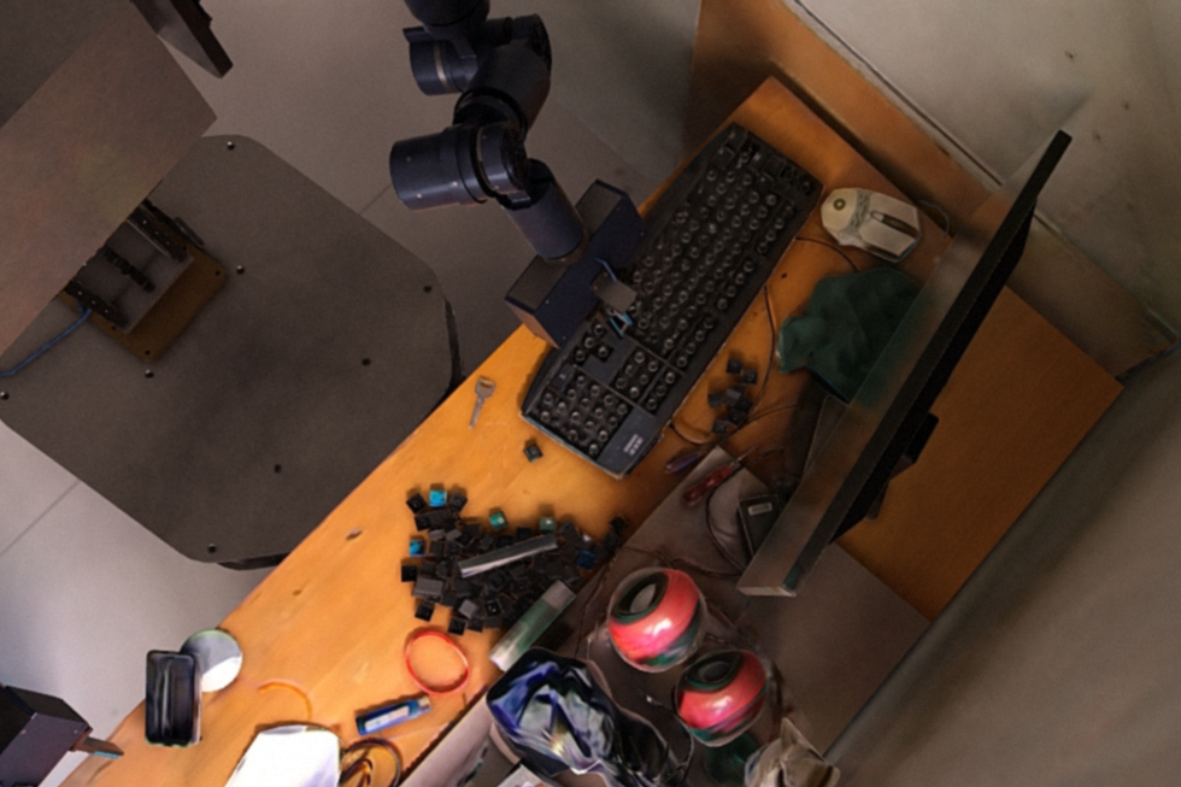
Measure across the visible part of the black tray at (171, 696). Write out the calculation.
Real span ≈ 9.8 cm
Edges: (173, 747), (174, 650)
Span in the image = sqrt((174 - 173)^2 + (747 - 650)^2) = 97 px
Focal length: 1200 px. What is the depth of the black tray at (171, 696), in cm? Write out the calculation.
Distance = focal length * real span / span in the image = 1200 * 9.8 / 97 = 121.2 cm
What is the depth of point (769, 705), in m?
1.33
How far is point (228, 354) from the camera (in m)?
1.72
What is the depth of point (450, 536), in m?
1.32
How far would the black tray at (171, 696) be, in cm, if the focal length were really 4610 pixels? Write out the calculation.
Distance = focal length * real span / span in the image = 4610 * 9.8 / 97 = 465.8 cm
